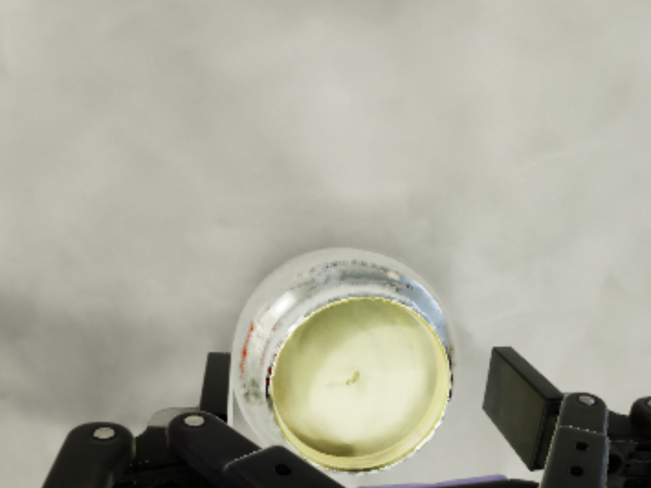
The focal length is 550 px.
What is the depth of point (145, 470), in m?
0.11
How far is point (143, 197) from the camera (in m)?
0.22
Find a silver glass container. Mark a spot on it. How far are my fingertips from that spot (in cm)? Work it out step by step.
Where the fingertips would meet: pixel (361, 367), depth ≈ 17.0 cm
Silver glass container: pixel (356, 378), depth ≈ 17.3 cm
Forward = object depth - fingertip depth = 17.3 - 17.0 = 0.3 cm
Right of the fingertips ≈ -0.1 cm
Down from the fingertips ≈ 0.4 cm
Straight-line distance = √(forward² + right² + down²) = √(0.3² + (-0.1)² + 0.4²) = 0.5 cm
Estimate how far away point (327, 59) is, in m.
0.21
